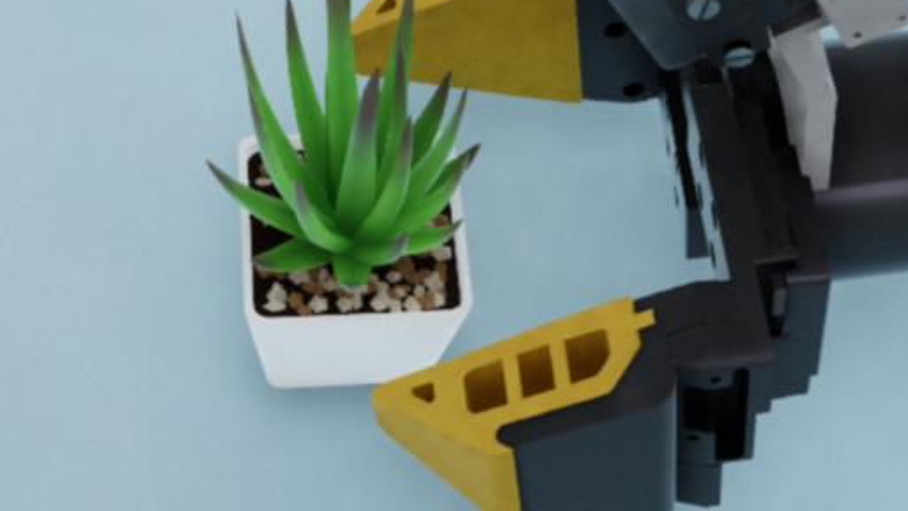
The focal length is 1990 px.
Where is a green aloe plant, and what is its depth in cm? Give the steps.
Location: (314, 287)
Edge pixels: (226, 191), (458, 132)
Apparent span = √((458 - 226)² + (191 - 132)²) = 239 px
Real span ≈ 5.1 cm
Distance from the camera = focal length · real span / apparent span = 1990 · 5.1 / 239 = 42.5 cm
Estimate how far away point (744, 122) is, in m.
0.432
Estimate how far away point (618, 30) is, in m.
0.497
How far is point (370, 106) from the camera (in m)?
0.379
